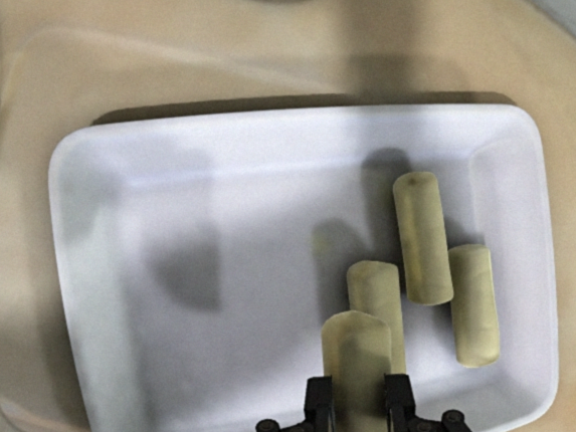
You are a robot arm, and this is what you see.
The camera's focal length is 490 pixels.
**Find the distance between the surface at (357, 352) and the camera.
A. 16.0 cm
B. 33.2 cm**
A. 16.0 cm

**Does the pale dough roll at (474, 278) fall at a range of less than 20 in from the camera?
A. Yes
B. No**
A. Yes

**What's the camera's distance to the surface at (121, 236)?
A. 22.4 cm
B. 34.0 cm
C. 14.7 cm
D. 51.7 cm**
A. 22.4 cm

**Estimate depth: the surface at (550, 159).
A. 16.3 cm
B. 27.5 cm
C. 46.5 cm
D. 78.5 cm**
B. 27.5 cm

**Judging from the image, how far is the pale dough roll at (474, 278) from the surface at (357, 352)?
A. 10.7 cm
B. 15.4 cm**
A. 10.7 cm

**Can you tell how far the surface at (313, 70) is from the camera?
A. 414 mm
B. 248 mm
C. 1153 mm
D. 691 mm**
B. 248 mm

